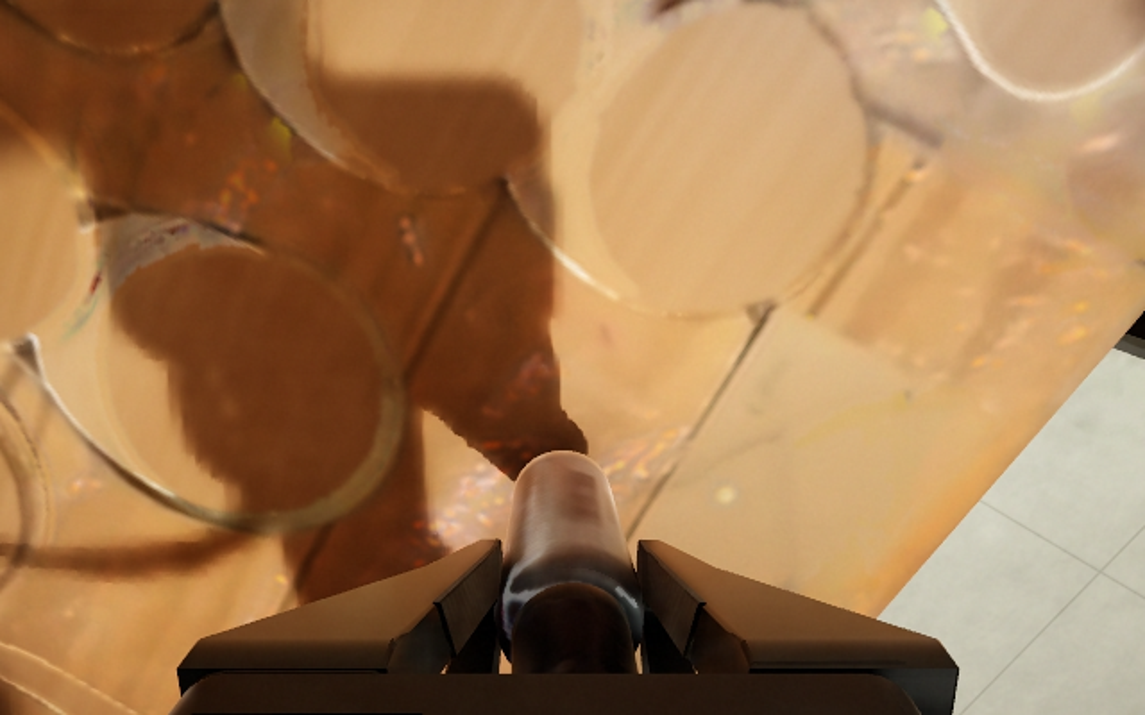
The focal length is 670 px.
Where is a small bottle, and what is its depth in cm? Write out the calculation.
Position in the image: (560, 512)
Edge pixels: (502, 560), (627, 548)
Size in the image = √((627 - 502)² + (560 - 548)²) = 126 px
Real size ≈ 2.6 cm
Depth = focal length × real size / size in the image = 670 × 2.6 / 126 = 13.8 cm
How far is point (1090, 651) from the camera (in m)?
1.17
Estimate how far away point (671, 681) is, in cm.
6.2
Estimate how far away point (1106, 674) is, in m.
1.19
